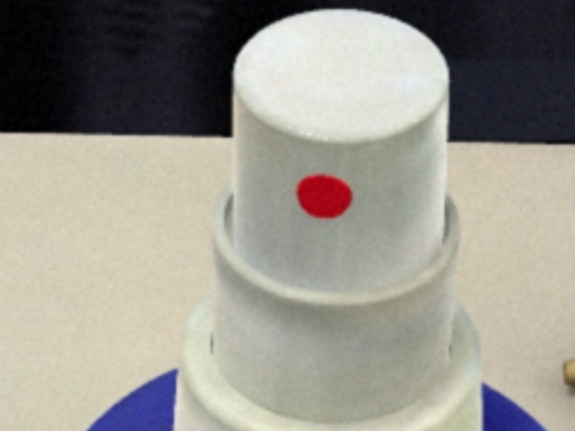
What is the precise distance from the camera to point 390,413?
0.264m

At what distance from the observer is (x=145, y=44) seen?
72.92 inches

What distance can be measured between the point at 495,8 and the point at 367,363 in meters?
1.641

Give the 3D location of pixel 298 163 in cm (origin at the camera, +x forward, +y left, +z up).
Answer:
(24.8, -0.1, 0.4)

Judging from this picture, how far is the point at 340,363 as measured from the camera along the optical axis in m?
0.258

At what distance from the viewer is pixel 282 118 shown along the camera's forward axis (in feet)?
0.813

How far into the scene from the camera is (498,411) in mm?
294

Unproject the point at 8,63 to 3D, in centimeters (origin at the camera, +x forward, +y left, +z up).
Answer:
(183.5, 16.4, 9.0)

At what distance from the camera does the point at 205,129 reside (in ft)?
5.870

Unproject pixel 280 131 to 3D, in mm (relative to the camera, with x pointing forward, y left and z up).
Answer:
(247, 1, 7)

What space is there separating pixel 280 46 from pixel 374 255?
0.061 ft

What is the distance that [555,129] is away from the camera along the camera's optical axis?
1660 mm

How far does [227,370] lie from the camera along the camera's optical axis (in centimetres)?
26.6

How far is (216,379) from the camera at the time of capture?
10.51 inches
